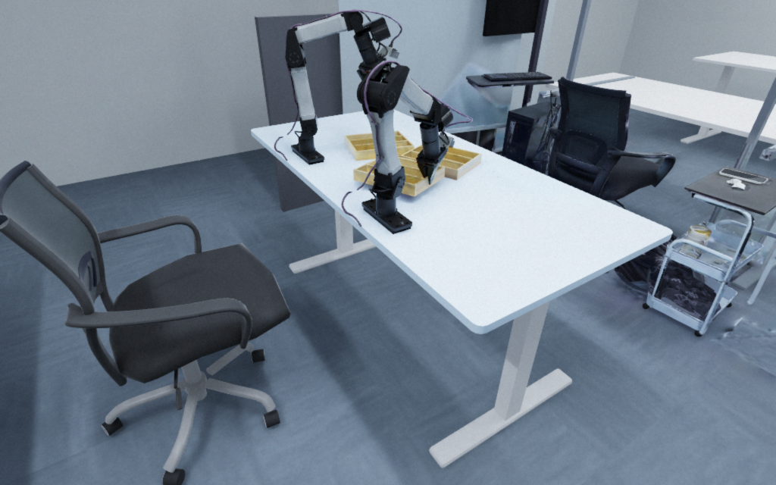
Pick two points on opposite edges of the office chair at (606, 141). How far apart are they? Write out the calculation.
True span ≈ 63.1 cm
Endpoints: (559, 121), (671, 169)
Span in pixels = √((671 - 559)² + (169 - 121)²) = 122 px
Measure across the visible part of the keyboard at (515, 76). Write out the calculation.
True span ≈ 43.9 cm
Endpoints: (483, 78), (547, 75)
Span in pixels = √((547 - 483)² + (78 - 75)²) = 64 px
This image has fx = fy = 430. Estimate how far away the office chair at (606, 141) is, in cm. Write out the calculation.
Distance = focal length × true span / span in pixels = 430 × 63.1 / 122 = 222.4 cm
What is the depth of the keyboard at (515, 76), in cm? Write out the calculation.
Distance = focal length × true span / span in pixels = 430 × 43.9 / 64 = 295.0 cm
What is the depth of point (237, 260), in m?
1.59
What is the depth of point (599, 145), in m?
2.20
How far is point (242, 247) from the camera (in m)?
1.68
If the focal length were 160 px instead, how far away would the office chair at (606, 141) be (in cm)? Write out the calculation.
Distance = focal length × true span / span in pixels = 160 × 63.1 / 122 = 82.8 cm
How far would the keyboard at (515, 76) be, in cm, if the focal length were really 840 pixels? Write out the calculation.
Distance = focal length × true span / span in pixels = 840 × 43.9 / 64 = 576.2 cm
